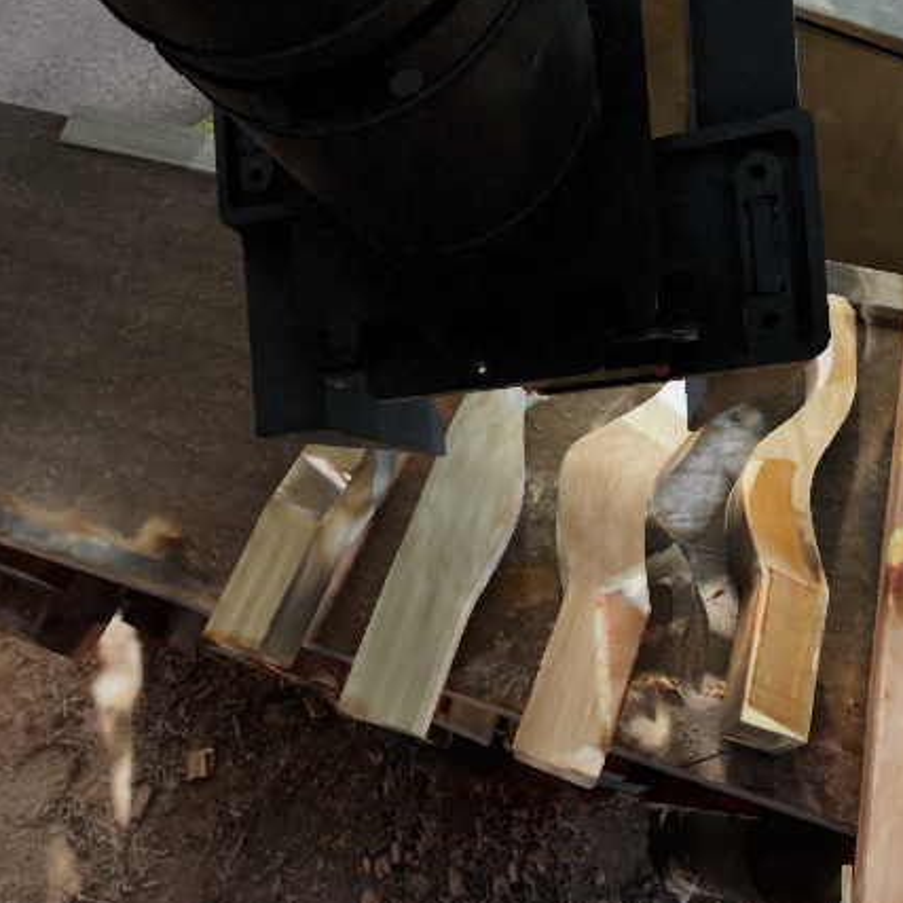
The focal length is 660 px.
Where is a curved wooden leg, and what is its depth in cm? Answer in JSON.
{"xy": [299, 565], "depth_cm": 46.7}
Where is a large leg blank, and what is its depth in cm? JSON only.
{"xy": [472, 491], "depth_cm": 46.9}
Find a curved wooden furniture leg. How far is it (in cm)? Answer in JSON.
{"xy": [768, 677], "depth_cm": 41.8}
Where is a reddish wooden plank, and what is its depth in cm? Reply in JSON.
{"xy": [901, 870], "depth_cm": 40.4}
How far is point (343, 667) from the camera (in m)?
0.678
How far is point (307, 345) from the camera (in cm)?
16.2
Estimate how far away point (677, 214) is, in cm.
13.7
